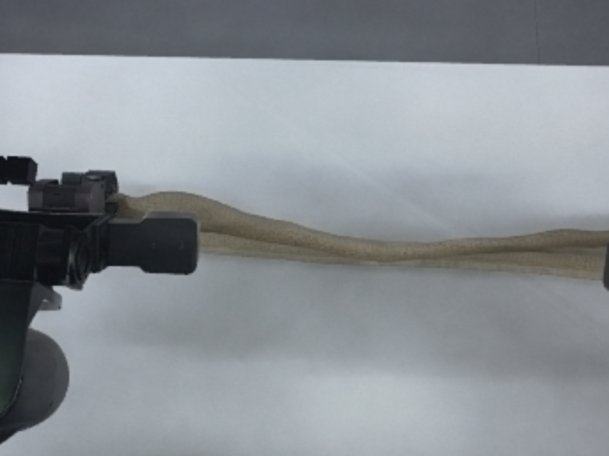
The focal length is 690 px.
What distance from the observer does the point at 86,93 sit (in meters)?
0.98

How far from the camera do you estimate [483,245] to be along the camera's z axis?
77.1cm

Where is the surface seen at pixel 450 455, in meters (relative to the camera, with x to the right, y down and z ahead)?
(0.172, 0.270, 0.834)

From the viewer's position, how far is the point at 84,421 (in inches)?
32.65

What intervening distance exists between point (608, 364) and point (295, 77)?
0.56m

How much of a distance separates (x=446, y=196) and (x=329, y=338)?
252 mm

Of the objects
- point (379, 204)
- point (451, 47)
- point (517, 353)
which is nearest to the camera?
point (517, 353)

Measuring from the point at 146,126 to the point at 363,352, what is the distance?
43.2 cm

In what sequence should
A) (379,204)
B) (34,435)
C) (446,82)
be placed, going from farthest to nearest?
(446,82) → (379,204) → (34,435)

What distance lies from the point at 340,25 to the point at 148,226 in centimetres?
156.5

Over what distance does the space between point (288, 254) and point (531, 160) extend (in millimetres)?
361

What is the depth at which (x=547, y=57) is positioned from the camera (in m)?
1.96

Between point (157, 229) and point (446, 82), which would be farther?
point (446, 82)

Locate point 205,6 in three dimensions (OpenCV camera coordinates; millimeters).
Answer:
(-291, -650, 1999)

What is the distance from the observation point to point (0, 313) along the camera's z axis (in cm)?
42.1

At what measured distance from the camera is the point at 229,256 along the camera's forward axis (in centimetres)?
90.5

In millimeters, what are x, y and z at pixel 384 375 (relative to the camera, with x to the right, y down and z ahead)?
(98, 182, 862)

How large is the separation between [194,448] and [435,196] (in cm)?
45.2

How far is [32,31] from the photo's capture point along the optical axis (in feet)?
6.42

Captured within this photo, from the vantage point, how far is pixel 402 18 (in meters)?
2.00

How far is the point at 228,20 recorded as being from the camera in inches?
78.08

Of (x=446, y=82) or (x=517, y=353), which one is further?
(x=446, y=82)

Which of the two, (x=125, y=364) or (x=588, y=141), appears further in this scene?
(x=588, y=141)
